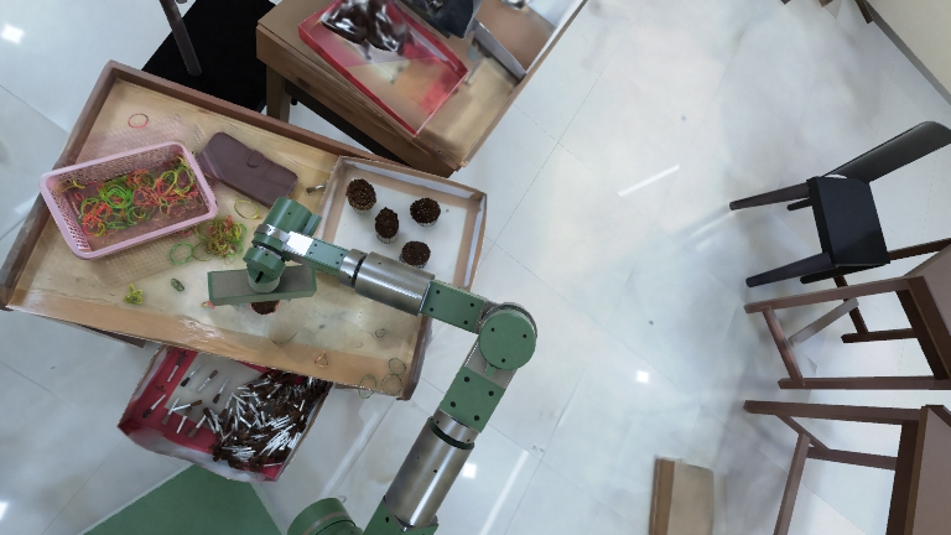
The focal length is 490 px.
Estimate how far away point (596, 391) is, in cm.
205.0
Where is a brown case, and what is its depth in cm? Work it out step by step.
Location: (217, 165)
Edge pixels: (235, 191), (257, 150)
Size in the image = sqrt((257 - 235)^2 + (191 - 150)^2) = 47 px
Physical size ≈ 9.5 cm
Distance from the camera = focal length * physical size / size in the image = 490 * 9.5 / 47 = 99.0 cm
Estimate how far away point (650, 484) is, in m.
2.052
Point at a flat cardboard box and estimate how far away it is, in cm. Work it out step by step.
Location: (689, 513)
Edge pixels: (656, 496), (714, 496)
Size in the image = 714 - 656 = 58 px
Physical size ≈ 25.8 cm
Distance from the camera = focal length * physical size / size in the image = 490 * 25.8 / 58 = 218.0 cm
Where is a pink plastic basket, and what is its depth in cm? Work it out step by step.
Location: (114, 245)
Edge pixels: (114, 153), (144, 242)
Size in the image = sqrt((144 - 114)^2 + (242 - 153)^2) = 94 px
Physical size ≈ 16.7 cm
Distance from the camera = focal length * physical size / size in the image = 490 * 16.7 / 94 = 87.1 cm
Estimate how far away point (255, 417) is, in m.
1.084
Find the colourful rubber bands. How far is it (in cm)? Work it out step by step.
Location: (152, 197)
Edge pixels: (127, 174), (144, 221)
Size in the image = sqrt((144 - 127)^2 + (221 - 174)^2) = 50 px
Physical size ≈ 9.2 cm
Distance from the camera = focal length * physical size / size in the image = 490 * 9.2 / 50 = 90.2 cm
